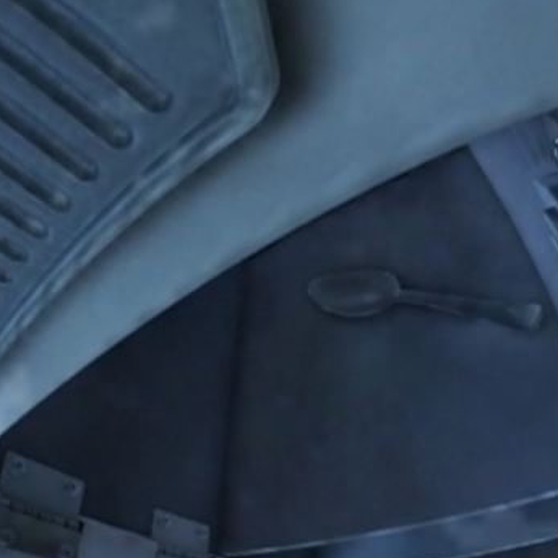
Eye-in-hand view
(1) From the camera's point of view, is the spoon at (347, 292) more than 500 mm away?
A: Yes B: No
Solution: B
(2) Find the distance between point (323, 448) and the camera.
A: 244 mm B: 368 mm
Solution: A
(3) How far is point (65, 307) from the spoon at (347, 292)?
A: 507 mm B: 263 mm
Solution: B
(4) What's the distance from my viewpoint to point (138, 429)?
A: 452 mm B: 244 mm C: 1554 mm D: 838 mm
Solution: B
(5) Where along the depth axis is point (450, 450), counting from the camera?
A: 117 mm B: 194 mm
Solution: B
(6) What is the distance between the camera and point (36, 321)?
A: 318 mm B: 68 mm C: 147 mm D: 31 mm
Solution: B
(7) How far is point (265, 289) from where the picture was taken?
A: 392 mm B: 573 mm
Solution: A
